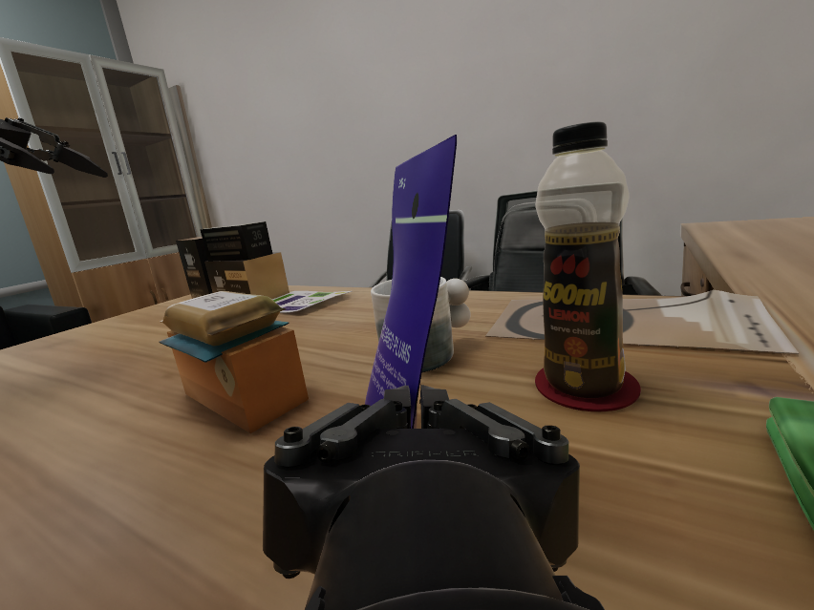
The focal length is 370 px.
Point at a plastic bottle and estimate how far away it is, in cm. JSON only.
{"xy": [588, 338], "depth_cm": 31.3}
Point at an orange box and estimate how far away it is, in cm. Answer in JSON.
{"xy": [253, 398], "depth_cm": 34.7}
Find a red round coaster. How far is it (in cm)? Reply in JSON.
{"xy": [552, 393], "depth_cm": 34.6}
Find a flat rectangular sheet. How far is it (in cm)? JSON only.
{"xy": [668, 324], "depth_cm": 46.4}
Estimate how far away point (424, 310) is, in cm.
21.2
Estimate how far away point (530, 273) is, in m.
1.239
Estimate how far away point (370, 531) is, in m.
0.065
